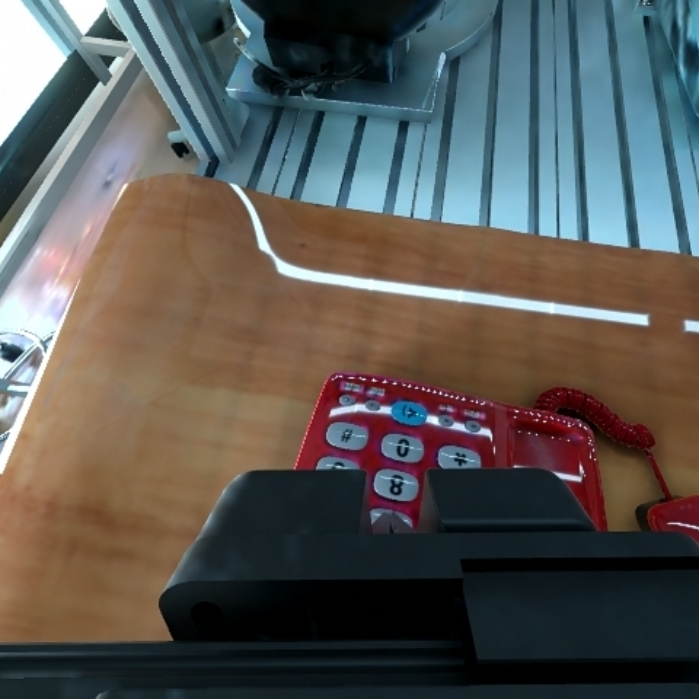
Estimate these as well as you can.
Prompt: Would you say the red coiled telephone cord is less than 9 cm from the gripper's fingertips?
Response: nope

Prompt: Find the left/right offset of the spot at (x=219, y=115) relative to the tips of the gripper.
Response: left by 13.7 cm

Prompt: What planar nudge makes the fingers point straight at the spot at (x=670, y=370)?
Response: right by 19.9 cm, up by 2.4 cm

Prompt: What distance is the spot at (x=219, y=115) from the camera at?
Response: 27.4 cm

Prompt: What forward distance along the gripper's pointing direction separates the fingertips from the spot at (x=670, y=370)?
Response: 10.0 cm

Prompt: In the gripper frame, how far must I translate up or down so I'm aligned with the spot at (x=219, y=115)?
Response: up by 19.9 cm

